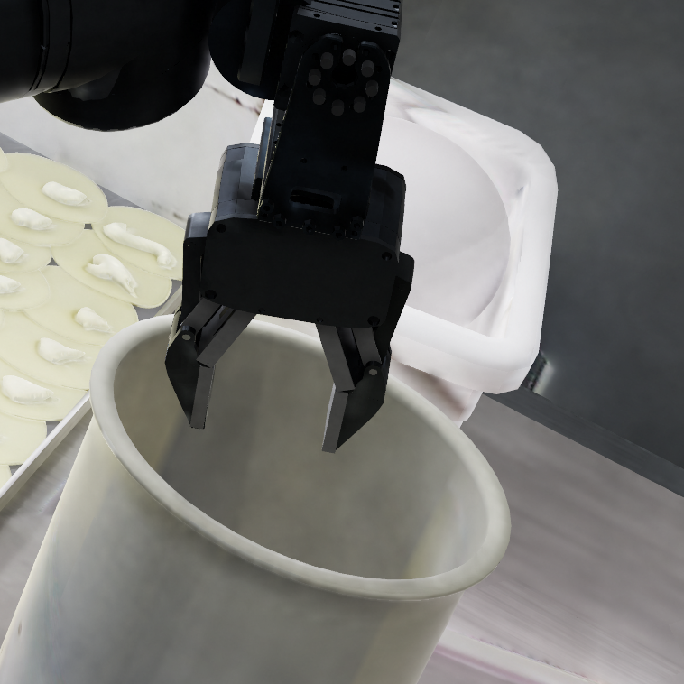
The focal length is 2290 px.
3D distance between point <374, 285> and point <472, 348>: 10.7 in
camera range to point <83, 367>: 55.4 in
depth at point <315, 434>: 44.3 in
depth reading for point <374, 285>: 37.0 in
